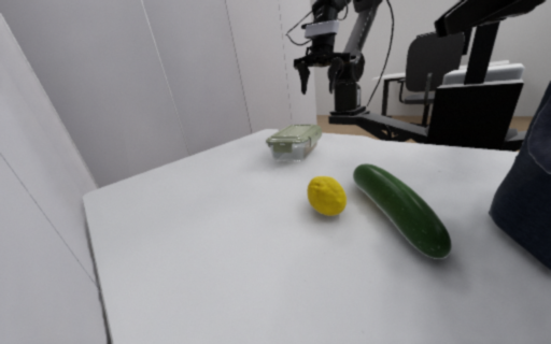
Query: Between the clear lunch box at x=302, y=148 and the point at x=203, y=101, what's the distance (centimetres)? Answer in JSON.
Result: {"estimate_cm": 83.6}
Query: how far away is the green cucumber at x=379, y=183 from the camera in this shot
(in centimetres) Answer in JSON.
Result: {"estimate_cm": 25.4}
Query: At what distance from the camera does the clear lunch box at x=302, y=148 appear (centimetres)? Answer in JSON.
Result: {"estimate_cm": 42.9}
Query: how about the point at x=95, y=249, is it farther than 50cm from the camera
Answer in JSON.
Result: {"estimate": false}
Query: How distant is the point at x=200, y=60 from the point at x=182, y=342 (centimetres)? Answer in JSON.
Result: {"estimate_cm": 113.6}
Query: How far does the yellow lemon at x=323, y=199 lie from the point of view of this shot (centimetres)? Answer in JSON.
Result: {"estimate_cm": 24.8}
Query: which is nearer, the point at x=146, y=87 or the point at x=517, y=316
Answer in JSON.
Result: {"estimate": "point at x=517, y=316"}
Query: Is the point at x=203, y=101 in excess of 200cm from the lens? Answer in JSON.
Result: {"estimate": false}
